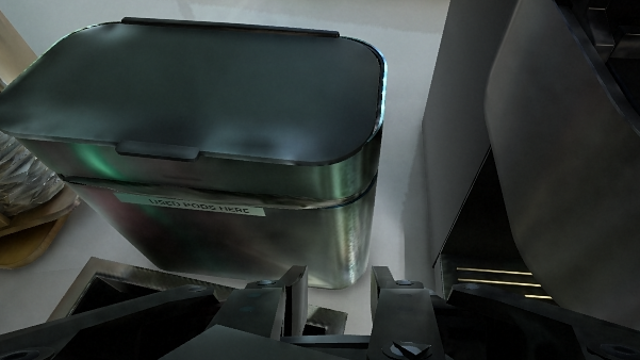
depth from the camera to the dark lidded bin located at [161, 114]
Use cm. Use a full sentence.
The photo places the dark lidded bin located at [161, 114] at a depth of 21.8 centimetres.

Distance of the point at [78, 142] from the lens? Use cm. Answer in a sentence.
The distance from the camera to the point at [78, 142] comes out to 21.3 centimetres.

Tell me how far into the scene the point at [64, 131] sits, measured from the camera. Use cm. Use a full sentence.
Measured from the camera, the point at [64, 131] is 21.4 centimetres away.

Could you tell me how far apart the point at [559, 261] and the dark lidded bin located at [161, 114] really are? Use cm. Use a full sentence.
Going straight from the point at [559, 261] to the dark lidded bin located at [161, 114] covers 22.3 centimetres.

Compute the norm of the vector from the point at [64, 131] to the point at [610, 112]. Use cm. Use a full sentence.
The 3D distance between the point at [64, 131] and the point at [610, 112] comes to 26.3 centimetres.

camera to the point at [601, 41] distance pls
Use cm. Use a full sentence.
Relative to the camera, the point at [601, 41] sits at a depth of 12.6 centimetres.

